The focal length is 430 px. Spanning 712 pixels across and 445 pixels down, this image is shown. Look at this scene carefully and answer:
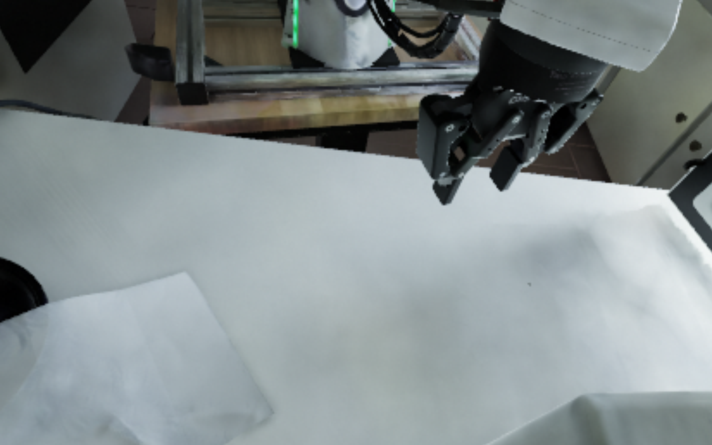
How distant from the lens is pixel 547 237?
560 millimetres

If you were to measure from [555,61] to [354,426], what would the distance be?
0.34 metres

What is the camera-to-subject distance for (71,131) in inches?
22.52

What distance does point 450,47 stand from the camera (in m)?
0.80

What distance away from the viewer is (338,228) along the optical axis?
530 millimetres

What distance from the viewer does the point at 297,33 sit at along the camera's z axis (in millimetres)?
640

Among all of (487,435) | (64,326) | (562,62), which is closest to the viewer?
(562,62)

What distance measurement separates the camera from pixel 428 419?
0.41m

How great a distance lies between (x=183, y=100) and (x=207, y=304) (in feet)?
1.04

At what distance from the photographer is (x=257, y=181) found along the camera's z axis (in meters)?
0.56

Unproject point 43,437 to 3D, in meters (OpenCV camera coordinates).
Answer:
(-0.236, 0.162, 0.343)

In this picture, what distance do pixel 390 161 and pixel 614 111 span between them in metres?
1.51

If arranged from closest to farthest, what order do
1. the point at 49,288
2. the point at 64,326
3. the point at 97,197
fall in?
the point at 64,326 < the point at 49,288 < the point at 97,197

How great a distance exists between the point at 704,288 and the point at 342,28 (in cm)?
59.9

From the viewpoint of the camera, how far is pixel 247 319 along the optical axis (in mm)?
449

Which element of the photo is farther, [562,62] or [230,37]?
[230,37]

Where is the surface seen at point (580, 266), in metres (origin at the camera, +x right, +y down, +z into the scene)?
(0.287, 0.056, 0.538)

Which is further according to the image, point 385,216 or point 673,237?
point 673,237

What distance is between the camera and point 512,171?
347 mm

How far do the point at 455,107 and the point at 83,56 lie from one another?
1517 mm

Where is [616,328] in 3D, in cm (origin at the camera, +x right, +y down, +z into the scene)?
(30.3, 12.3, 49.0)

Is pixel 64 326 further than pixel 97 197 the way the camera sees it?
No

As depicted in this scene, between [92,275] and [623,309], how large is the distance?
0.60 meters
